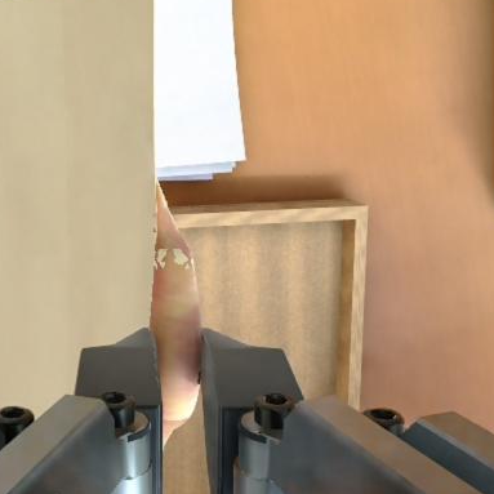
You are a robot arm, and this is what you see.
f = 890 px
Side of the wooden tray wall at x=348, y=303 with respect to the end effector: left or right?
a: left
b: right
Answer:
b
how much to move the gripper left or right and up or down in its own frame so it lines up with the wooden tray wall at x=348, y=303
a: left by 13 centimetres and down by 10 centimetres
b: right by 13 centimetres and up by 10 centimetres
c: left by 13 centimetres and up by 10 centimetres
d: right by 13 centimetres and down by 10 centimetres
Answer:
d
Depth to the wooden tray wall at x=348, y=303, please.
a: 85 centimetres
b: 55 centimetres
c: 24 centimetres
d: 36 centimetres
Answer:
b
